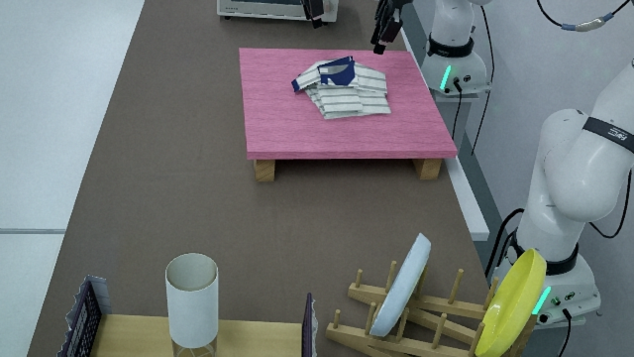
Of the light blue plate at (400, 293) and the board at (266, 92), the more distant from the viewpoint is the board.
From where the picture was taken, point (131, 224) is about 1.3 m away.
distance from point (411, 203) to the yellow plate at (509, 306) is roughly 0.4 m
The camera sees the tall glass at (197, 277) at a depth of 0.9 m.
Of the yellow plate at (509, 306) and the striped shirt at (363, 83), the one with the larger depth is the striped shirt.
In the real scene, the wooden dish rack at (395, 346) and the board at (266, 92) are separated by 0.7 m, point to point.
The camera's distance to the wooden dish rack at (395, 346) comes out to 1.1 m.
